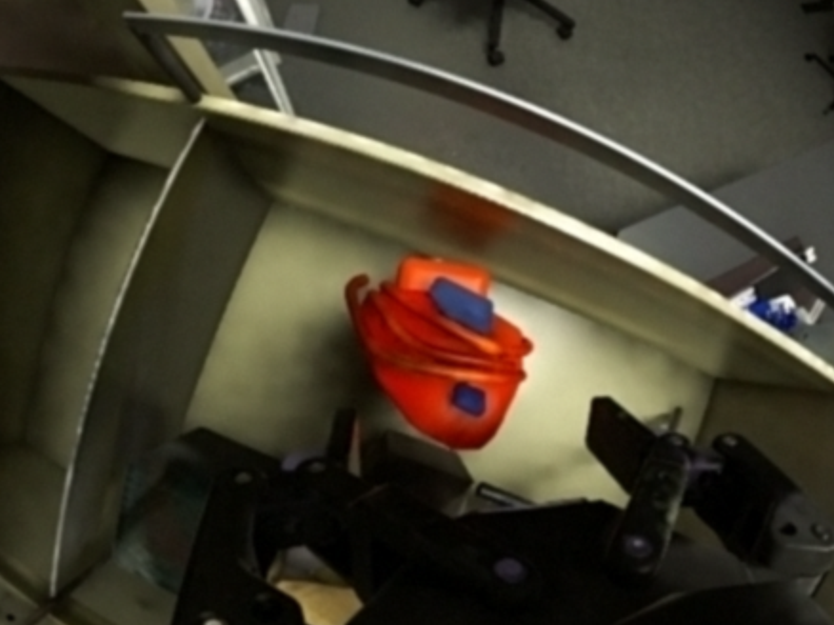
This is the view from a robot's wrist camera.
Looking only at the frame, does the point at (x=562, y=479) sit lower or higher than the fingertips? In the frame, the point at (x=562, y=479) appears lower than the fingertips.
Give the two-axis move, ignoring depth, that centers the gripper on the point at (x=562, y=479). To point right at the point at (x=562, y=479), I need to shift 0.123 m to the right and 0.145 m down.
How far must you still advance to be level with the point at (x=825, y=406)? Measured along the approach axis, the fingertips are short of the point at (x=825, y=406) by 0.030 m.
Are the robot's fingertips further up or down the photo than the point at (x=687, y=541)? In the photo, the robot's fingertips appear further up.
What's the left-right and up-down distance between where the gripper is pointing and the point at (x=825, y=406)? You point straight at the point at (x=825, y=406) after moving 0.290 m to the right and 0.038 m down.
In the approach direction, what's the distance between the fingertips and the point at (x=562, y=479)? The along-axis distance from the fingertips to the point at (x=562, y=479) works out to 0.154 m.
